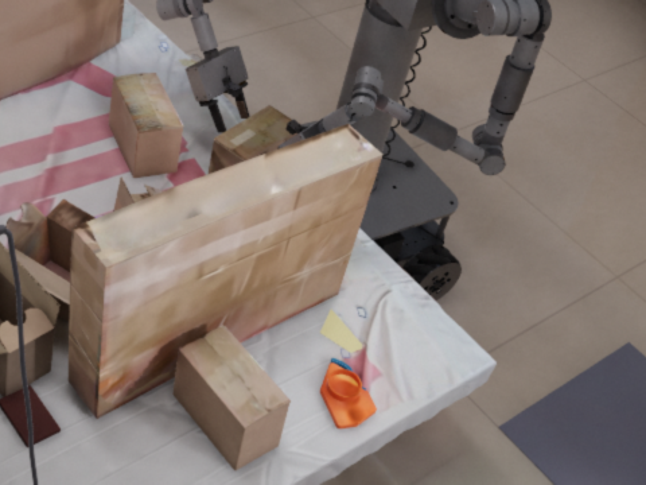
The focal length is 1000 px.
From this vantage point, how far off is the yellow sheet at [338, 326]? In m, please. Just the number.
2.21
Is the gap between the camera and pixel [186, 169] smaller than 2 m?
no
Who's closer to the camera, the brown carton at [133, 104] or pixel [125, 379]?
pixel [125, 379]
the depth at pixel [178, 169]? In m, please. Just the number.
2.46
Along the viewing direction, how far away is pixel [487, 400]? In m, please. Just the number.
2.80
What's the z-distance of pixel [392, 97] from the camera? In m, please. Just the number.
2.62
